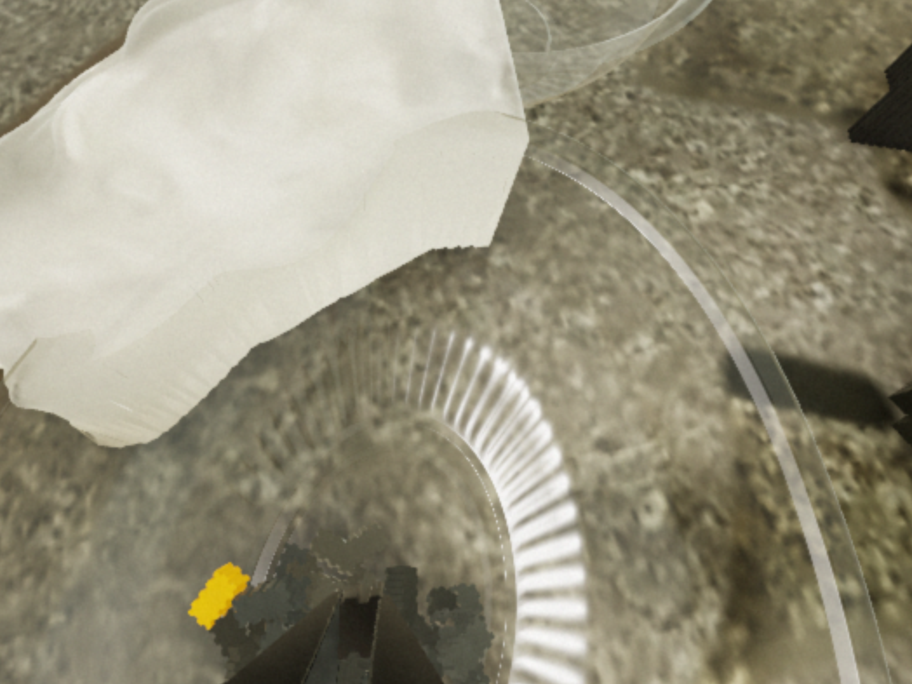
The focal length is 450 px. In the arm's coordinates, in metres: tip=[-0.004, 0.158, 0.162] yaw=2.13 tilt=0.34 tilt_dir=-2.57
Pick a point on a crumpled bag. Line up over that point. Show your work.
Crumpled bag: pixel (248, 67)
Going straight down, the gripper lands at: (380, 567)
Offset right in the picture ≈ -0.023 m
Offset up in the picture ≈ 0.090 m
Picture right, in the arm's axes = (cos(yaw), sin(yaw)) = (cos(2.13), sin(2.13)) = (-0.531, 0.848)
Picture up, in the arm's axes = (-sin(yaw), cos(yaw)) = (-0.848, -0.531)
Move = offset right * picture right + offset up * picture up = -0.023 * (-0.531, 0.848) + 0.090 * (-0.848, -0.531) = (-0.064, -0.067) m
Target = tip + move = (-0.004, 0.158) + (-0.064, -0.067) = (-0.068, 0.091) m
Length of the move = sqrt((-0.064)^2 + (-0.067)^2) = 0.093 m
Lined up already (within 0.02 m)? 0.093 >= 0.02, so no
